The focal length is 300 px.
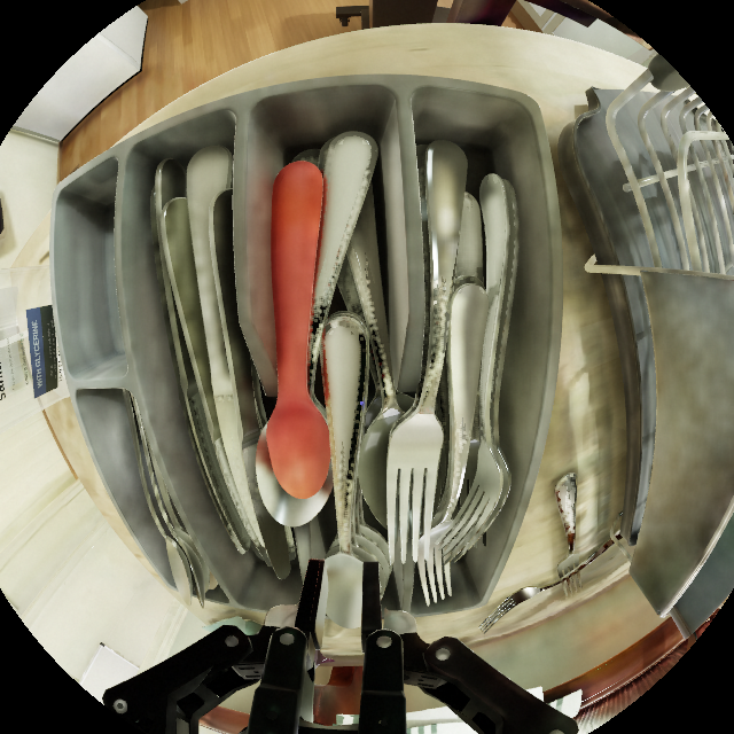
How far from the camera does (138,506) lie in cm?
15.0

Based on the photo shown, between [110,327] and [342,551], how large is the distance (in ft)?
0.657

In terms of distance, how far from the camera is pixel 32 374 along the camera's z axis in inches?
3.64

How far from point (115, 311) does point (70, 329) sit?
1.42 inches

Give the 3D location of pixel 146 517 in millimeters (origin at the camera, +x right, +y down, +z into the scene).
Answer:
(-163, 112, 155)

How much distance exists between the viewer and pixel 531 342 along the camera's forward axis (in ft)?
0.379

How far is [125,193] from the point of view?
0.085m

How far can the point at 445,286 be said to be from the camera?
118 mm

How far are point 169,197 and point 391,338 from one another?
0.432ft

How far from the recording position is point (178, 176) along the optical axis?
0.350ft

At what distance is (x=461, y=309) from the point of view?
0.119 meters

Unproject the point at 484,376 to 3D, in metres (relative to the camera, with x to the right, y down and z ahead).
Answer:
(0.054, 0.004, 0.129)

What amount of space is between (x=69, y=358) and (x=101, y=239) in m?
0.079

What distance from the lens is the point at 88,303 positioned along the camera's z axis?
0.399 feet

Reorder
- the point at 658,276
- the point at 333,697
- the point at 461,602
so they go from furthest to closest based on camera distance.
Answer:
the point at 333,697 > the point at 461,602 > the point at 658,276

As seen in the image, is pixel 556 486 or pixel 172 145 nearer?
pixel 172 145

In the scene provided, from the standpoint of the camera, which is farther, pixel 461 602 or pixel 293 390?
pixel 461 602
